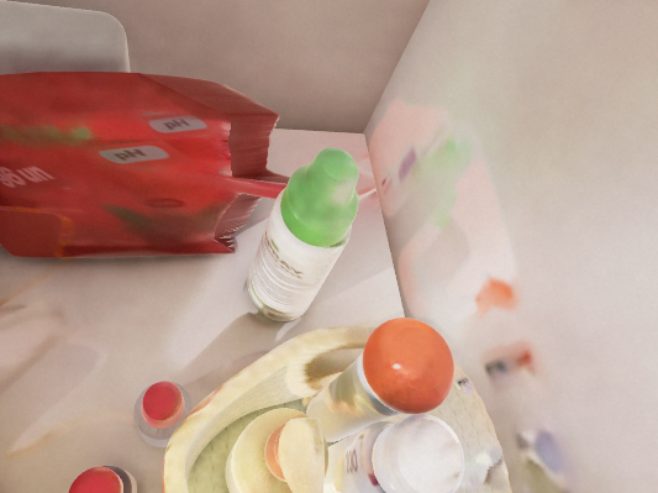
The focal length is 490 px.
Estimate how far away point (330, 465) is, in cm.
29.6
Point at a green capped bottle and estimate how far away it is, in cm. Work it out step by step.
Position in the image: (273, 277)
Endpoints: (260, 242), (324, 280)
Size in the image = sqrt((324 - 260)^2 + (280 - 242)^2) = 74 px
Actual size: about 4.9 cm
Distance from the camera = focal length * actual size / size in the image = 490 * 4.9 / 74 = 32.4 cm
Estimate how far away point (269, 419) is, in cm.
27.0
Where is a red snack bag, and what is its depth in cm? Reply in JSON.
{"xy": [63, 200], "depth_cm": 31.8}
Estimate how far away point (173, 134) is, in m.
0.284
